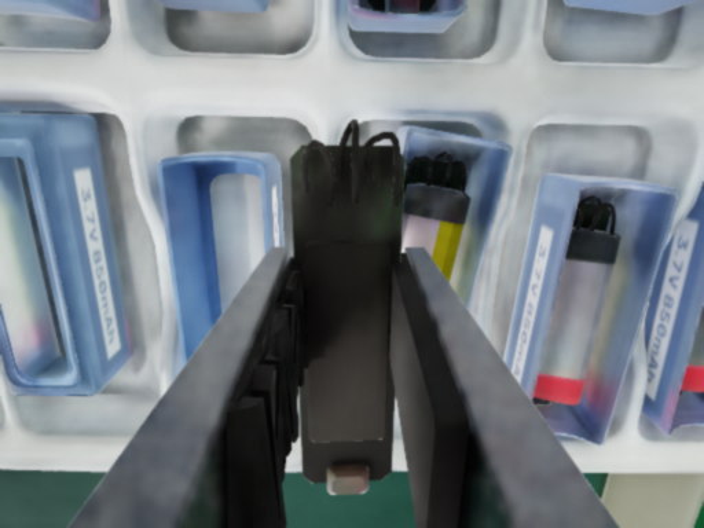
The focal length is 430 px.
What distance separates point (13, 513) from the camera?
0.175m

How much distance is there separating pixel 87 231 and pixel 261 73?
0.066m

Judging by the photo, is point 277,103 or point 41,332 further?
point 41,332

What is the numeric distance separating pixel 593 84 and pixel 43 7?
133 millimetres

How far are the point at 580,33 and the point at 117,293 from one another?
0.156 m

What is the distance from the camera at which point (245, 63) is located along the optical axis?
10.4cm

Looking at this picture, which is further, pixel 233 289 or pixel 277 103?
pixel 233 289

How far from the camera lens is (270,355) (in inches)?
1.94

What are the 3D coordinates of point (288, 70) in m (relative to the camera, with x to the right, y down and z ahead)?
(-0.015, -0.047, 0.105)

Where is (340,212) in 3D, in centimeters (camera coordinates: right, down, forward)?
(-0.2, -0.9, 7.3)

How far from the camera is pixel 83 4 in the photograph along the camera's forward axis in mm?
108

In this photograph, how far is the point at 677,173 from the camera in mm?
118

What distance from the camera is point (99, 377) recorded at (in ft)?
0.420

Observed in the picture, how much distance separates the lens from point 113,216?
0.440 feet

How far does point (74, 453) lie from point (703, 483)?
23.1 centimetres

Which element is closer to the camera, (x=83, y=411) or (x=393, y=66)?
(x=393, y=66)

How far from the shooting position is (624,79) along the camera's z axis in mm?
106

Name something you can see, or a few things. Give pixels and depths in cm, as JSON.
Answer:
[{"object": "blue housing", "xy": [187, 197], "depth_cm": 12.1}, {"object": "black electronic module", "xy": [349, 212], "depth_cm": 7.3}, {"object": "empty housing", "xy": [105, 325], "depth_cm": 13.1}]
